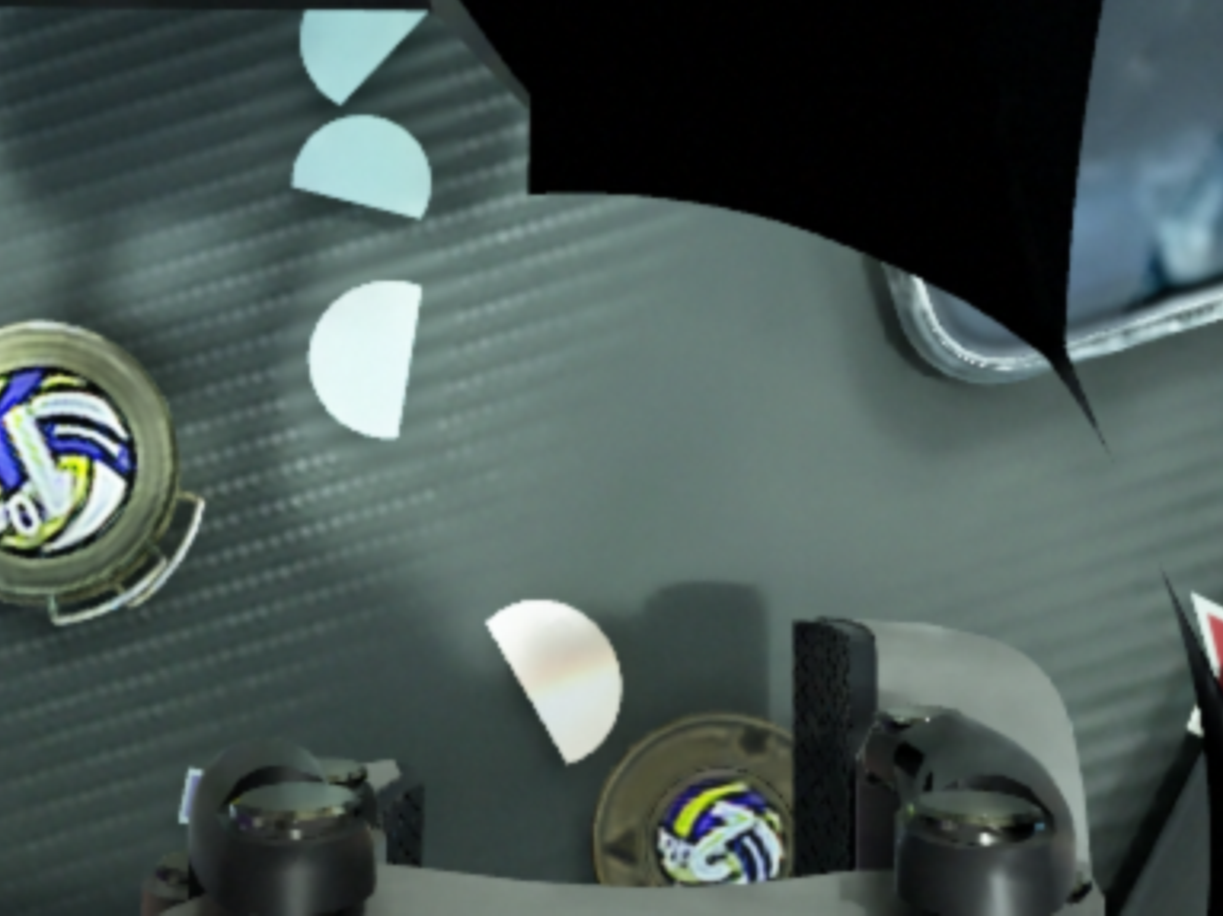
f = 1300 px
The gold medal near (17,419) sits 18 cm from the camera.
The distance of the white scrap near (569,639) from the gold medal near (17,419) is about 8 cm.
